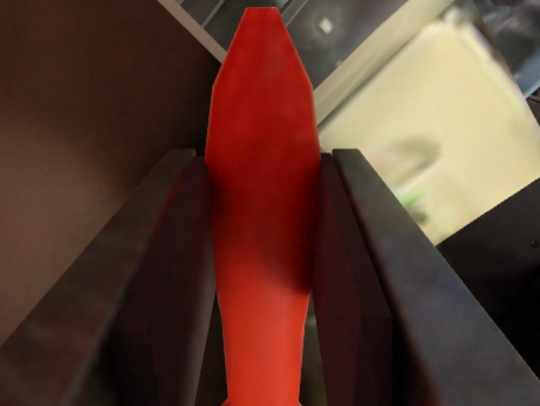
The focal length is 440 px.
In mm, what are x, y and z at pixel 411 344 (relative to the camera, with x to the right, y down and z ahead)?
(10, 10, 31)

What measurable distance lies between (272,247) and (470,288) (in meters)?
0.709

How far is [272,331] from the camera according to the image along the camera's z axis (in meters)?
0.074

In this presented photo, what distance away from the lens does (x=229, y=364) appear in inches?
3.18

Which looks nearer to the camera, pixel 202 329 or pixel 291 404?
pixel 202 329

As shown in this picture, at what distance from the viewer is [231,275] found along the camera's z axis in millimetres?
70

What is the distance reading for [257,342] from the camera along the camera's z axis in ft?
0.247

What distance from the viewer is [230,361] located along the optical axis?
8.0 cm

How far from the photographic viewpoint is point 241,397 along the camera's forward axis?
8.2 cm

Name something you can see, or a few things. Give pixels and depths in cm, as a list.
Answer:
- red handled paint brush (264,103): 5.8 cm

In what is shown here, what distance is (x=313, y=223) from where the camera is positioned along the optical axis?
0.219ft

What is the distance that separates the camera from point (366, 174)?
60 millimetres

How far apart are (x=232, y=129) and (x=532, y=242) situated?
70.9cm

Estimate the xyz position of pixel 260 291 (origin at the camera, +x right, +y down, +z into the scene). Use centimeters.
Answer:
(-0.2, 1.4, 7.0)

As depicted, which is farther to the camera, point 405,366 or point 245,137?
point 245,137

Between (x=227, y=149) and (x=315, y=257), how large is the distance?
0.022 metres

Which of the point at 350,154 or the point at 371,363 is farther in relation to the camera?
the point at 350,154
